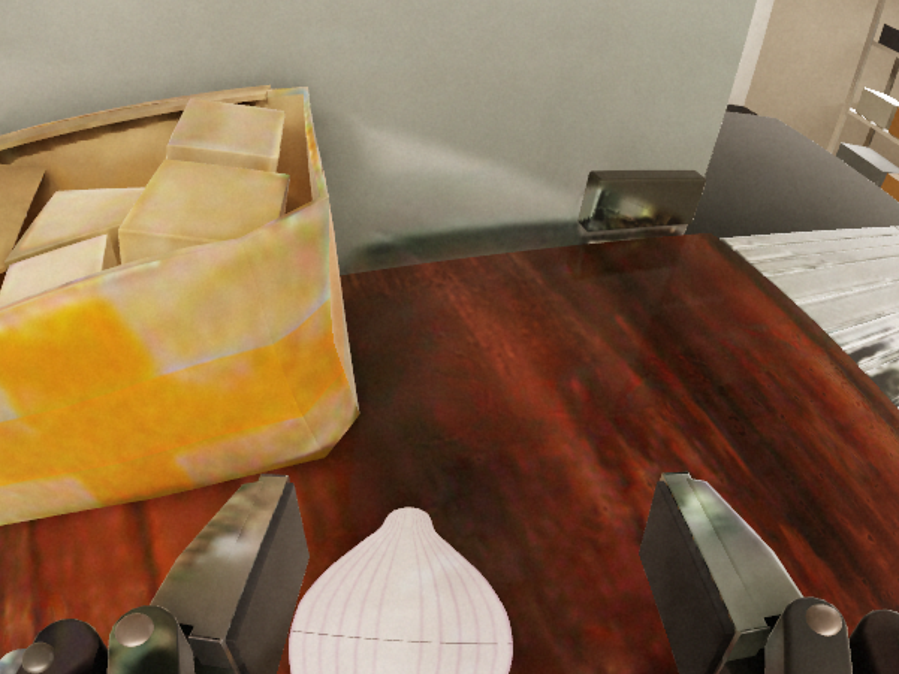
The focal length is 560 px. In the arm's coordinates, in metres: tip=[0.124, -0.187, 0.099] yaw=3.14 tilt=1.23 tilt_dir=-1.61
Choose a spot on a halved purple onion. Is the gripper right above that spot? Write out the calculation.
Halved purple onion: pixel (380, 586)
Where the gripper would land: (441, 641)
Gap right in the image ~ -0.022 m
Gap up in the image ~ 0.020 m
Image right, in the arm's axes = (cos(yaw), sin(yaw)) = (cos(3.14), sin(3.14)) = (-1.000, 0.002)
Image up, in the arm's axes = (-sin(yaw), cos(yaw)) = (-0.002, -1.000)
Move = gap right * image right + gap up * image up = -0.022 * (-1.000, 0.002) + 0.020 * (-0.002, -1.000) = (0.022, -0.020) m
New position = tip + move = (0.124, -0.187) + (0.022, -0.020) = (0.146, -0.207) m
Length of the move = sqrt(0.022**2 + (-0.020)**2) = 0.030 m
Lined up (within 0.02 m)? 0.030 >= 0.02, so no
